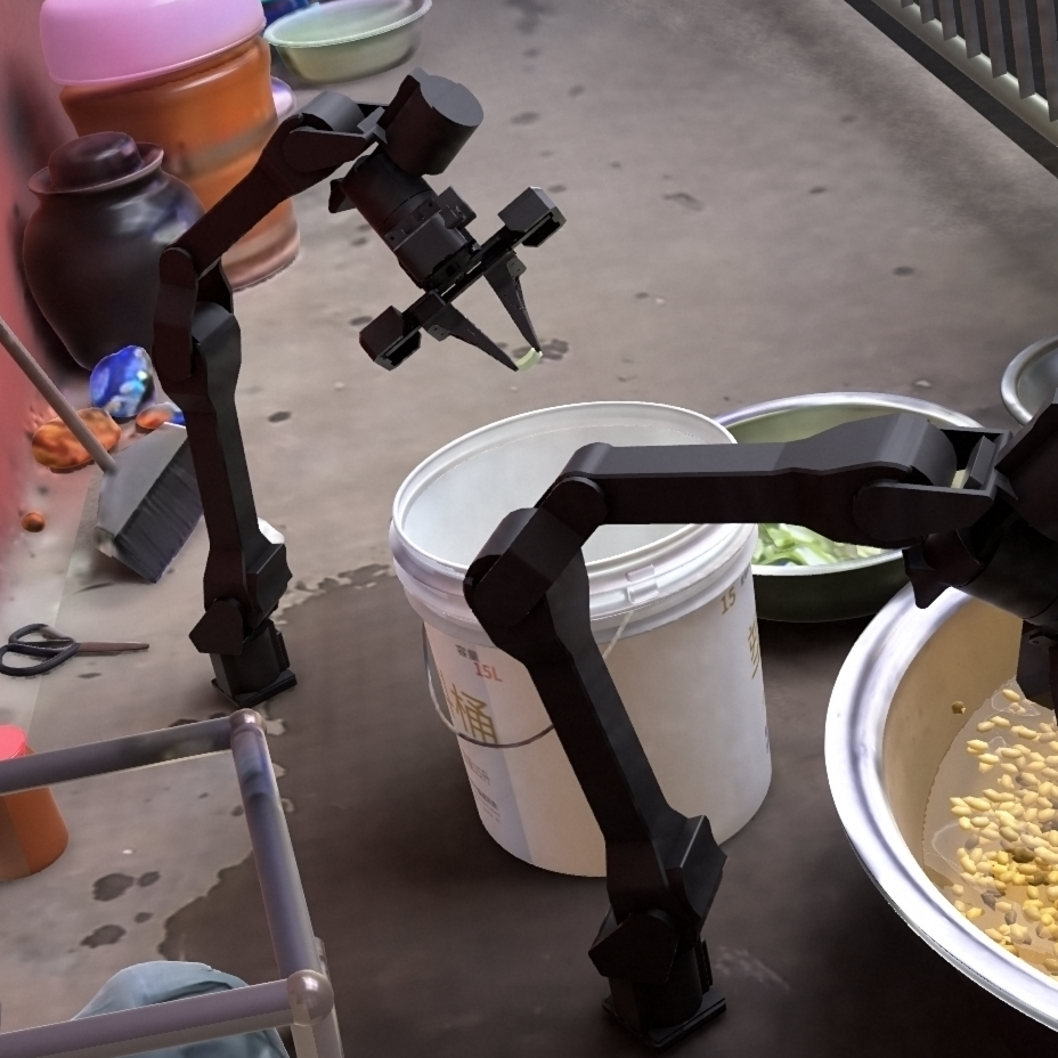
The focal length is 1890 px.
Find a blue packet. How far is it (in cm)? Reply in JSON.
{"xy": [124, 397], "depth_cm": 251.6}
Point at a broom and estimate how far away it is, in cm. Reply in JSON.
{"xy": [152, 482], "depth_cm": 220.4}
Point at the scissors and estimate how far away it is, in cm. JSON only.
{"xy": [65, 642], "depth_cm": 200.8}
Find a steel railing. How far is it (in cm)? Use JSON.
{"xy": [1017, 89], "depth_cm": 248.8}
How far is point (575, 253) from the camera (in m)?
2.730
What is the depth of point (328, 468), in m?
2.272
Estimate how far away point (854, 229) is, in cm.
257.7
